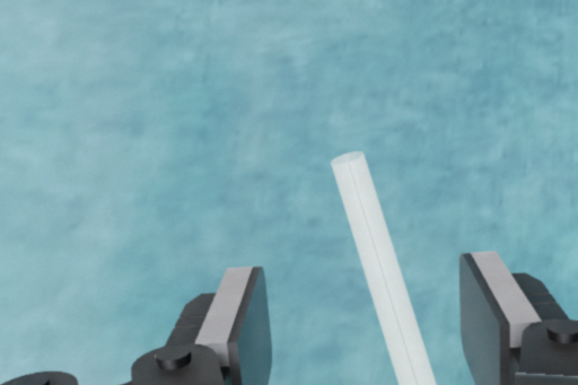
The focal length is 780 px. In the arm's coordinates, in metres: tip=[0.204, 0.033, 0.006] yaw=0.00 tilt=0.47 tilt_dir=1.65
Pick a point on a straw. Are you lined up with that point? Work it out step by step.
Straw: pixel (392, 316)
Going straight down, the gripper lands at: (375, 331)
Gap right in the image ≈ 0.006 m
Gap up in the image ≈ 0.004 m
Image right, in the arm's axes = (cos(yaw), sin(yaw)) = (cos(0.00), sin(0.00)) = (1.000, 0.000)
Image up, in the arm's axes = (-sin(yaw), cos(yaw)) = (0.000, 1.000)
Move = gap right × image right + gap up × image up = 0.006 × (1.000, 0.000) + 0.004 × (0.000, 1.000) = (0.006, 0.004) m
New position = tip + move = (0.204, 0.033) + (0.006, 0.004) = (0.210, 0.037) m
Distance to move = √(0.006² + 0.004²) = 0.007 m
Lined up (within 0.02 m)? 0.007 < 0.02, so yes
